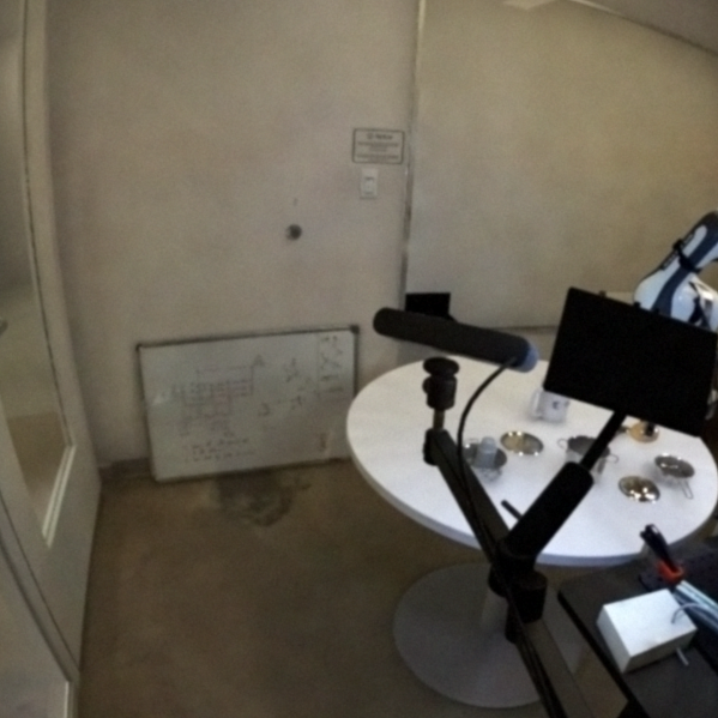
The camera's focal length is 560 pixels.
Of the two, the whiteboard located at (308, 399) and the white box located at (647, 627), the one nearest the camera is the white box.
The distance from the camera to the surface at (584, 142) is 7.3 feet.
The picture puts the surface at (282, 326) at a depth of 7.3 feet.
The picture puts the surface at (325, 490) at a depth of 7.4 feet.
The actual distance between the whiteboard located at (308, 399) and the white box located at (647, 627) is close to 6.0 feet.
